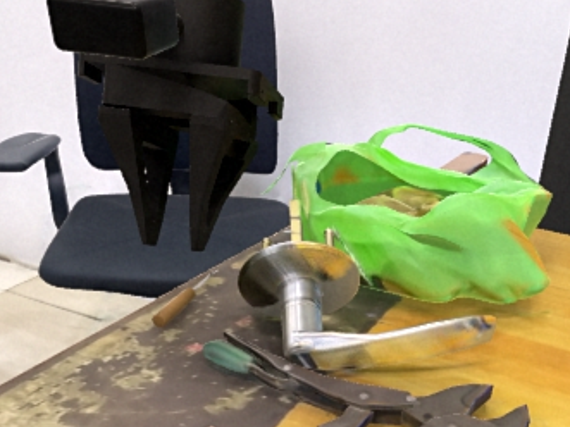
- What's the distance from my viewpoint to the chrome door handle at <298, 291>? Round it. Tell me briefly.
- The camera is 36 centimetres from the chrome door handle at <298, 291>.
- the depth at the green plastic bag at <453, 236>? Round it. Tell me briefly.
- Approximately 39 centimetres.
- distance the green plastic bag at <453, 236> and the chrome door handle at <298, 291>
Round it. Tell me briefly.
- It comes to 10 centimetres.
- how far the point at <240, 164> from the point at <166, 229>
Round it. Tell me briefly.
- Looks like 102 centimetres.
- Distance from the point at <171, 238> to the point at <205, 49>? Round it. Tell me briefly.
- roughly 102 centimetres
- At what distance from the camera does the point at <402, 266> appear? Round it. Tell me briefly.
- The camera is 41 centimetres from the point at <402, 266>.
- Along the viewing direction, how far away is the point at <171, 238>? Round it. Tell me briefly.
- The depth is 138 centimetres.
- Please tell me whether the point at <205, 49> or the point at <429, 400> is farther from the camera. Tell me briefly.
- The farther one is the point at <205, 49>.
